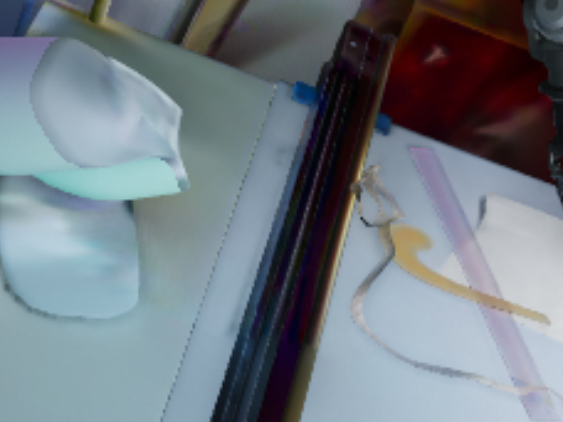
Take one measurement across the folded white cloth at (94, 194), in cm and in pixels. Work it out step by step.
Physical size: about 39.4 cm
Edge pixels: (23, 37), (138, 292)
Size in the image = sqrt((138 - 23)^2 + (292 - 37)^2) = 280 px
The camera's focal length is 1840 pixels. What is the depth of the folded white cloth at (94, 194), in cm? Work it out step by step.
Depth = focal length * physical size / size in the image = 1840 * 39.4 / 280 = 258.9 cm
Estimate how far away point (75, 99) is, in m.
2.556
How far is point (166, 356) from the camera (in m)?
2.472
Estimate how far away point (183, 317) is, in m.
2.548
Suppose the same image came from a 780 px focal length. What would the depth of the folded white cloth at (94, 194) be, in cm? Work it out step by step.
Depth = focal length * physical size / size in the image = 780 * 39.4 / 280 = 109.8 cm
